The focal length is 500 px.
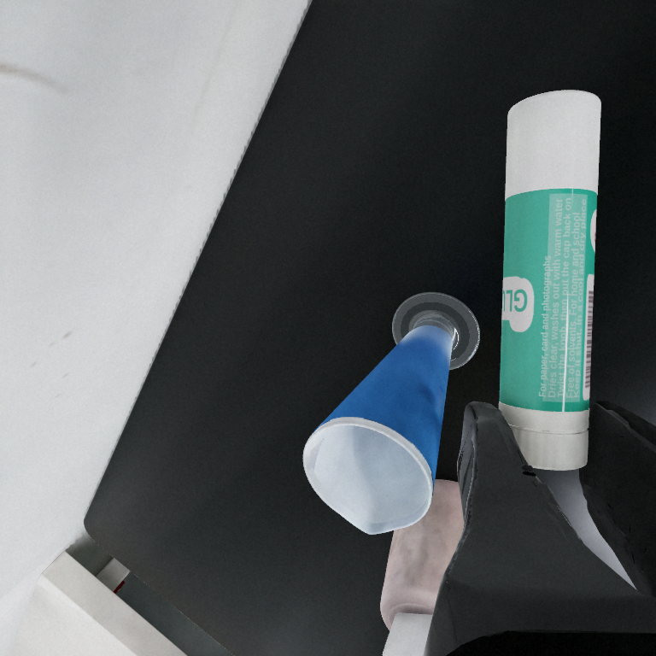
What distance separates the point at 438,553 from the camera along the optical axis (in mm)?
295

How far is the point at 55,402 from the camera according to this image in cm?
30.0

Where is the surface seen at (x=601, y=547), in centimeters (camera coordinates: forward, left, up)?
(31.4, -17.2, -13.8)

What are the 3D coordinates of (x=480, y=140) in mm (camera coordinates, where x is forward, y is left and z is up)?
(237, -72, 89)

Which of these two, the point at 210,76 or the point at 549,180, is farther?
the point at 210,76

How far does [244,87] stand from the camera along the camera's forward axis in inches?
9.62

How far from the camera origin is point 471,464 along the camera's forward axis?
10.5cm

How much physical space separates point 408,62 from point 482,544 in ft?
0.748

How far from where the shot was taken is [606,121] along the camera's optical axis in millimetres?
214

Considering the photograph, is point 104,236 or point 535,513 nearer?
point 535,513

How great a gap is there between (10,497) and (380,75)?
13.90 inches

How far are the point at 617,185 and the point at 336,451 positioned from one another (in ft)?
0.564

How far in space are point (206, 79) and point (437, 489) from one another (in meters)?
0.275

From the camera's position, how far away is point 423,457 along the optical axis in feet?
0.604

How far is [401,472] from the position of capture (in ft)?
0.724

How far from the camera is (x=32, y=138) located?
0.154 m

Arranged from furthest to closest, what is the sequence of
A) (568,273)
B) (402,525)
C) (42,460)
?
(42,460)
(402,525)
(568,273)
